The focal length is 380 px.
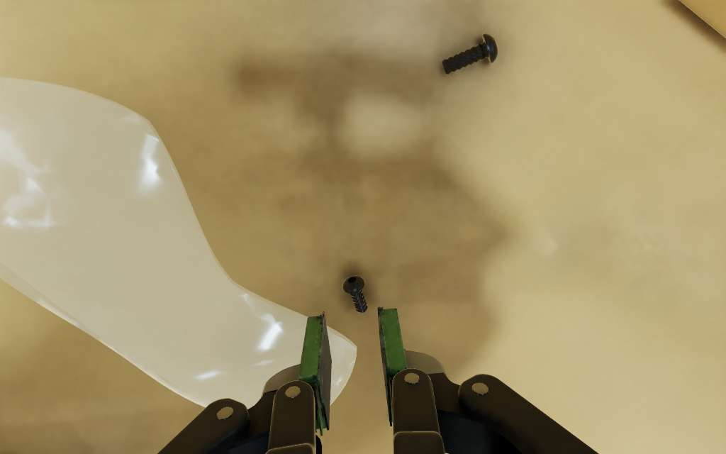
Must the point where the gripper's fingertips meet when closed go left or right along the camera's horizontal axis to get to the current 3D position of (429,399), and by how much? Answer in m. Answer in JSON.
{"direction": "right", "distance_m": 0.023}

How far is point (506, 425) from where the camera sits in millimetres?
96

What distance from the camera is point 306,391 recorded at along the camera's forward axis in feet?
0.37

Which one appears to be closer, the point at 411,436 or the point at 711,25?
the point at 411,436

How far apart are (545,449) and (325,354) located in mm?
79

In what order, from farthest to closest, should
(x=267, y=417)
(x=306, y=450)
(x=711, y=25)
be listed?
(x=711, y=25)
(x=267, y=417)
(x=306, y=450)

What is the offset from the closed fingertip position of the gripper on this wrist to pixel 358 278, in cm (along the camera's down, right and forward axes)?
(-2.1, 0.2, 1.8)

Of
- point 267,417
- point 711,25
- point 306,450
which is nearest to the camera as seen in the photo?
point 306,450

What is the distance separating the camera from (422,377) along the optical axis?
0.11 meters

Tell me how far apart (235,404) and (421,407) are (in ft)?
0.17

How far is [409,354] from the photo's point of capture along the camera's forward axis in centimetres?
13.0

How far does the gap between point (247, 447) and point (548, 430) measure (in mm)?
79

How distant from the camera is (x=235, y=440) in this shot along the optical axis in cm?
10.3

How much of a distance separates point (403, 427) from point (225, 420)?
0.159 ft

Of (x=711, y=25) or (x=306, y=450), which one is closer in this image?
(x=306, y=450)

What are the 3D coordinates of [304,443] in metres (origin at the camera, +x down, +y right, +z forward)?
(0.053, -0.014, 0.093)

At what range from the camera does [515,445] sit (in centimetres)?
9.4

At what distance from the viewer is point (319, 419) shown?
121mm

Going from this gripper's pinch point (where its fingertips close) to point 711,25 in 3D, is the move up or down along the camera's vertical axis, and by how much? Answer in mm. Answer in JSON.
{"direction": "up", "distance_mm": 118}

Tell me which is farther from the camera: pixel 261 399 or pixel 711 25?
pixel 711 25

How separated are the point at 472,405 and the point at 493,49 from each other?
0.12 metres

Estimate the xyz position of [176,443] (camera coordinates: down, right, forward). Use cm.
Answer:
(5.6, -4.9, 9.9)

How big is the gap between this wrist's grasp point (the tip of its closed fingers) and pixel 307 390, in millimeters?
48

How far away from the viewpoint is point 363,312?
7.26 inches

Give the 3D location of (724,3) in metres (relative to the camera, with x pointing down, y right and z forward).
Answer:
(-0.073, 0.118, 0.123)

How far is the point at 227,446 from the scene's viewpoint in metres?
0.10
